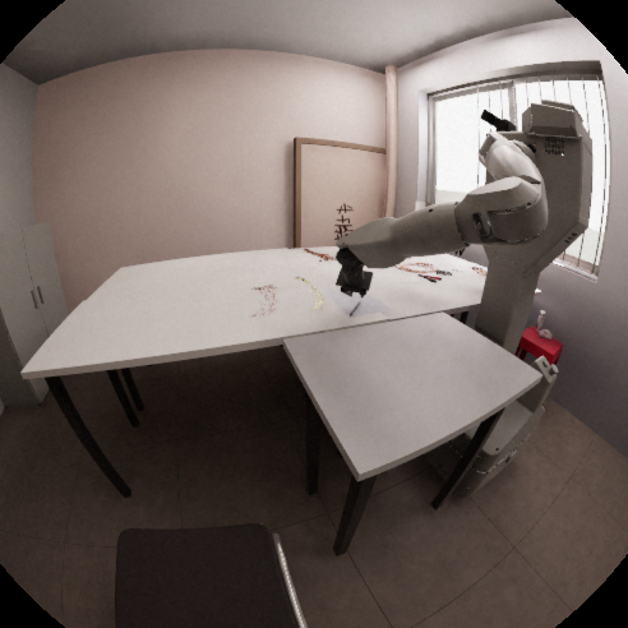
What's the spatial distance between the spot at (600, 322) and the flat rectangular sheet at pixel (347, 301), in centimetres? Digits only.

167.6

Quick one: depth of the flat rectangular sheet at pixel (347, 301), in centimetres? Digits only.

98.4

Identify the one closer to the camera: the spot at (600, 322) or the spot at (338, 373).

spot at (338, 373)

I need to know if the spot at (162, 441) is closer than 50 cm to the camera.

no

